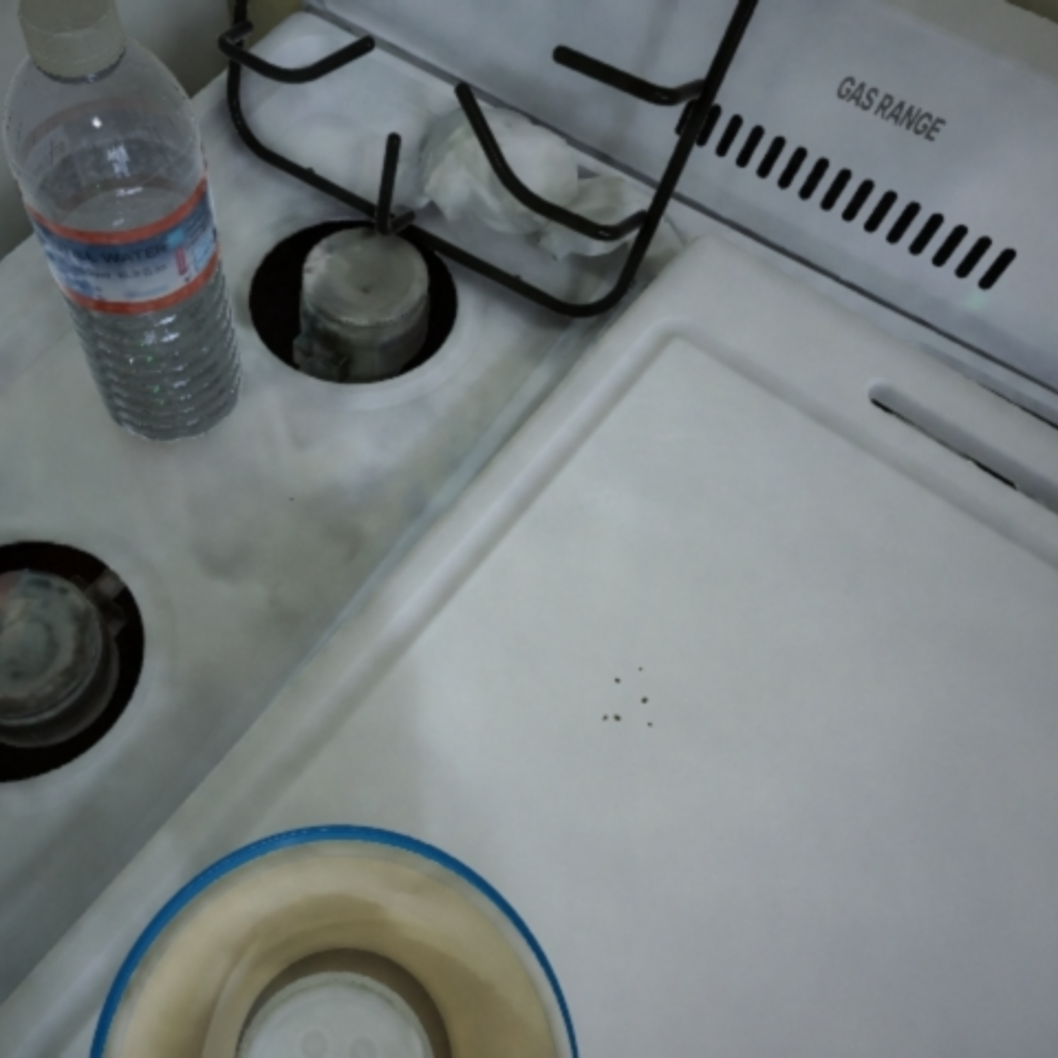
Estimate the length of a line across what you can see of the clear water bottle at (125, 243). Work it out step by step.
True span ≈ 6.1 cm
Edge pixels: (46, 259), (218, 226)
Apparent span = √((218 − 46)² + (259 − 226)²) = 175 px
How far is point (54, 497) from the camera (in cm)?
43.5
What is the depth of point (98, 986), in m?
0.292
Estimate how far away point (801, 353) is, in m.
0.401
